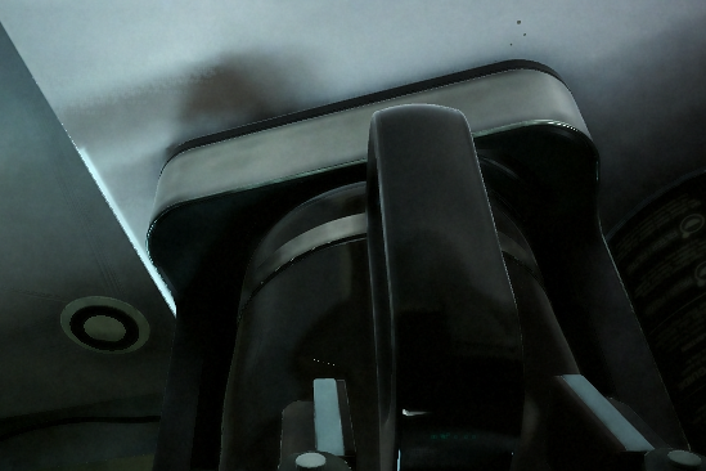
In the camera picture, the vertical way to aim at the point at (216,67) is up.
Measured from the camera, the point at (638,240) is 37 centimetres away.
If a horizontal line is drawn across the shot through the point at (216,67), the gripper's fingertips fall below it.
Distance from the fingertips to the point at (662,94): 24 centimetres.
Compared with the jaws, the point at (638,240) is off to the right.
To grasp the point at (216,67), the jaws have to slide left.
